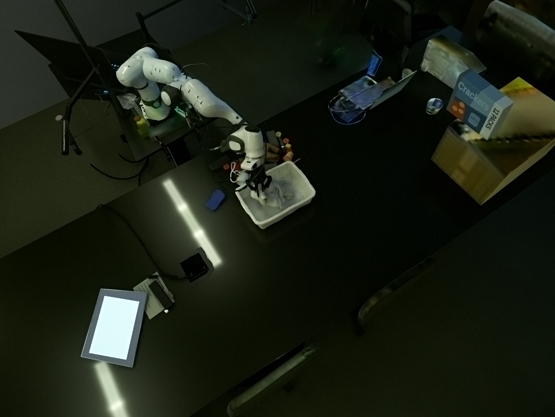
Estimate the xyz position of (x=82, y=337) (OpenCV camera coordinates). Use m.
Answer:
(-0.910, 0.602, 1.742)

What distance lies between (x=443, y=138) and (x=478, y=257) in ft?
3.51

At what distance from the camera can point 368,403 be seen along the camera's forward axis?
7.154ft

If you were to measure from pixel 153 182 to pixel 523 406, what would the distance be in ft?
8.09

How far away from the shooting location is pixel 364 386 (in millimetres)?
2225

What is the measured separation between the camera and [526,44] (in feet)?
7.72

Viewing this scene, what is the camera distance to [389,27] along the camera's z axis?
267.7 centimetres

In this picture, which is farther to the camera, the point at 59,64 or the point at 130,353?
the point at 59,64

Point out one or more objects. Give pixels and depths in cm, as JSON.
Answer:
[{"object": "tablet", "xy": [106, 336], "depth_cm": 169.4}, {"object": "laptop", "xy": [379, 90], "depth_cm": 237.9}, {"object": "cardboard box", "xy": [472, 160], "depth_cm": 185.2}]

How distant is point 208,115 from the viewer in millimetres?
1789

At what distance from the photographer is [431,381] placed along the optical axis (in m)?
2.21

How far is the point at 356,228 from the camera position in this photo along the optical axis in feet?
6.34

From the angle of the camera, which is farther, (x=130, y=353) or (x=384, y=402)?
(x=384, y=402)

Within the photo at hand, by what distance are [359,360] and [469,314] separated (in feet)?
2.54

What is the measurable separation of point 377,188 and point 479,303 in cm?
111.4

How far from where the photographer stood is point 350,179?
2.08 m

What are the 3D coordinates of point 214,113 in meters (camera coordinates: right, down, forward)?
(-0.301, -0.453, 1.781)

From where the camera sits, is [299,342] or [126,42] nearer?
[299,342]
